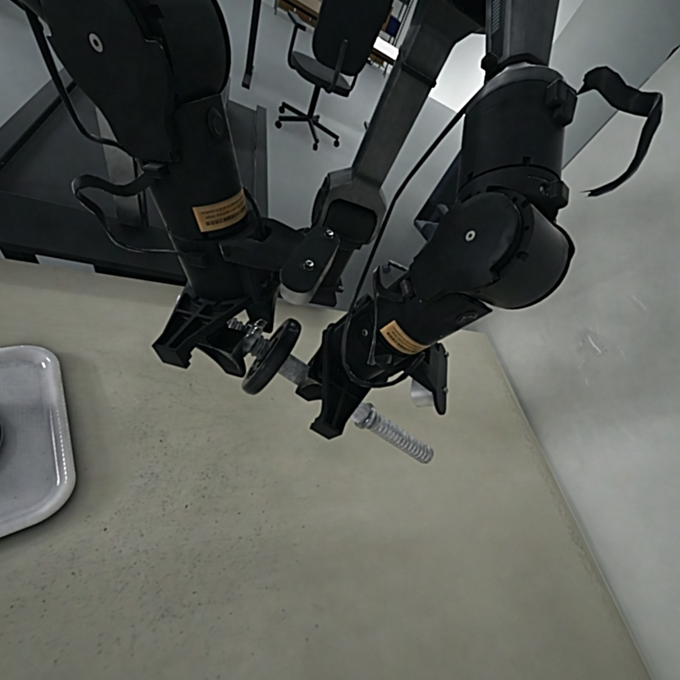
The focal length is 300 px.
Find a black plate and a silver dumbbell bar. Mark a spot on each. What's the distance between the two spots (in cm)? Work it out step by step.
Black plate: at (289, 334), depth ≈ 29.0 cm
Silver dumbbell bar: at (365, 416), depth ≈ 35.2 cm
Gap across the image ≈ 12.1 cm
Depth gap = 35.2 - 29.0 = 6.2 cm
Straight-line distance = √(gap across the image² + depth gap²) = √(12.1² + 6.2²) = 13.6 cm
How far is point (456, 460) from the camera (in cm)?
51.3
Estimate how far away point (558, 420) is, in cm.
59.1
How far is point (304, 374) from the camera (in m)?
0.324
